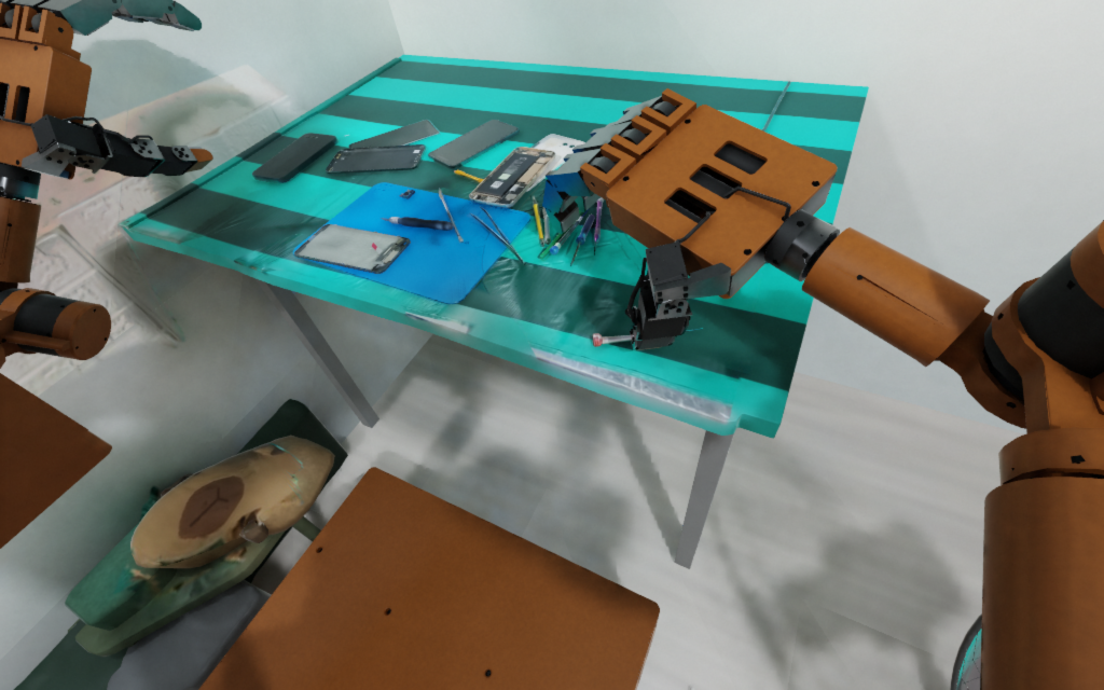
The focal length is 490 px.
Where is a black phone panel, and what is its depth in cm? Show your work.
Location: (344, 165)
Edge pixels: (330, 161), (422, 156)
Size in the image = √((422 − 330)² + (161 − 156)²) = 92 px
True size ≈ 16.1 cm
Depth = focal length × true size / size in the image = 490 × 16.1 / 92 = 85.8 cm
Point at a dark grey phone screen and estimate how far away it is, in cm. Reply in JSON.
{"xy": [427, 126], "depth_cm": 89.2}
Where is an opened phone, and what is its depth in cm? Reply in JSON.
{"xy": [504, 183], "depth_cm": 71.4}
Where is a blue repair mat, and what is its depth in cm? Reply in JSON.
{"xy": [443, 271], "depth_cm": 61.1}
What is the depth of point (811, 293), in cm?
33.7
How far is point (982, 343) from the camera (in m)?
0.284
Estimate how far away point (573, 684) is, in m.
0.684
